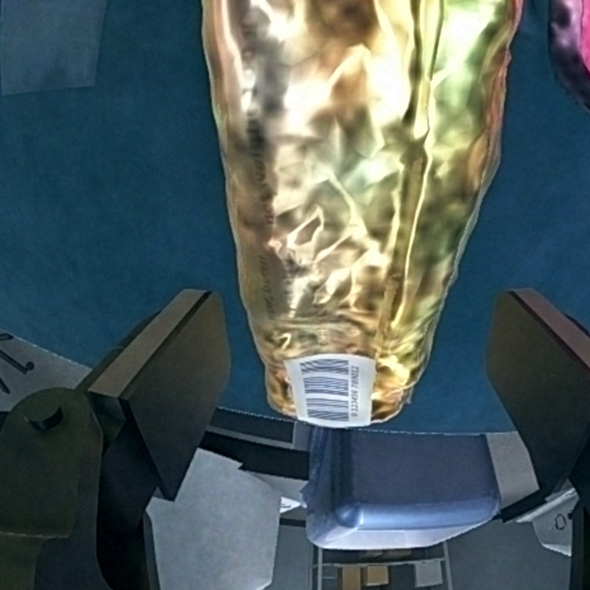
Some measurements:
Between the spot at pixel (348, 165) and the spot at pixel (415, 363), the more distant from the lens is the spot at pixel (415, 363).
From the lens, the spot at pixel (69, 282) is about 6.3 inches away.
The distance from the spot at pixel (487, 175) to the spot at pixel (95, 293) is 6.7 inches.
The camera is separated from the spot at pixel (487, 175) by 2.2 inches.
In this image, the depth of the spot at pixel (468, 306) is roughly 5.6 inches.
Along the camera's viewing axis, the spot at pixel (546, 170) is 3.8 inches out.
